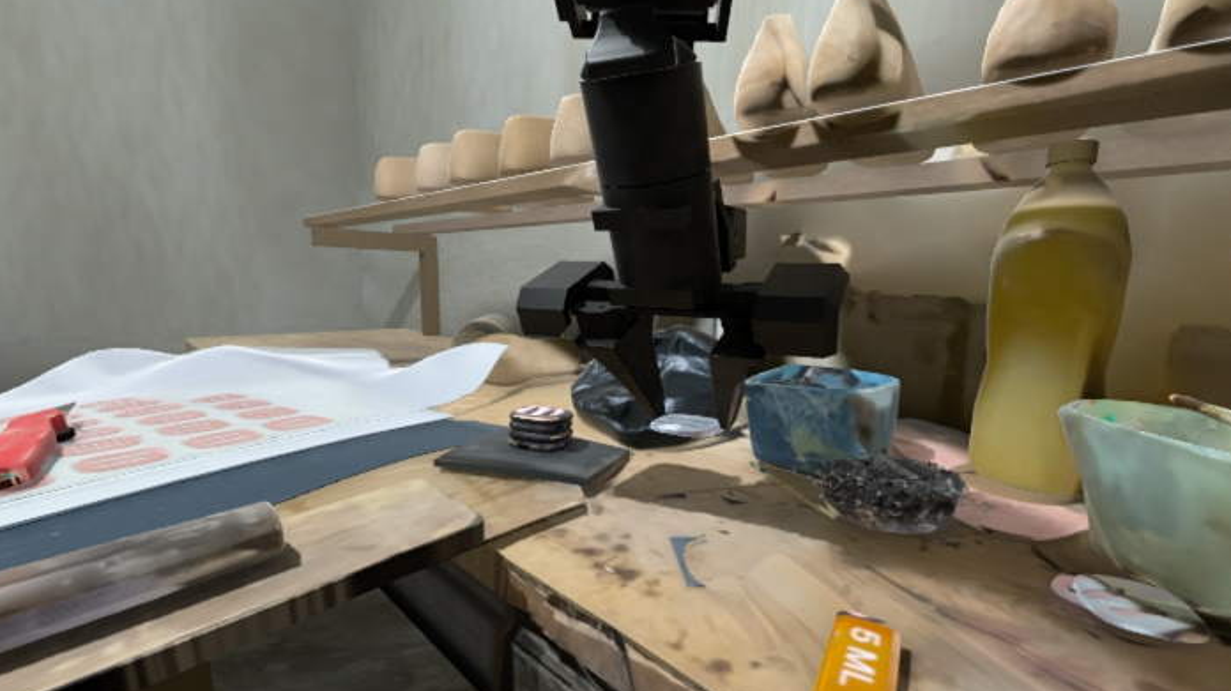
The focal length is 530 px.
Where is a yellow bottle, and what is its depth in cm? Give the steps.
Position in the image: (1049, 290)
Edge pixels: (1023, 489), (1082, 139)
Size in pixels = sqrt((1082 - 1023)^2 + (489 - 139)^2) = 355 px
True size: about 25.1 cm
Distance from the camera = focal length * true size / size in pixels = 530 * 25.1 / 355 = 37.5 cm
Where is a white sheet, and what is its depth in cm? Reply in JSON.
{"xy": [151, 407], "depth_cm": 48.9}
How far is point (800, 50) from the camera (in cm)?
34.1
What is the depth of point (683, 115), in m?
0.233
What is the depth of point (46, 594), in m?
0.173
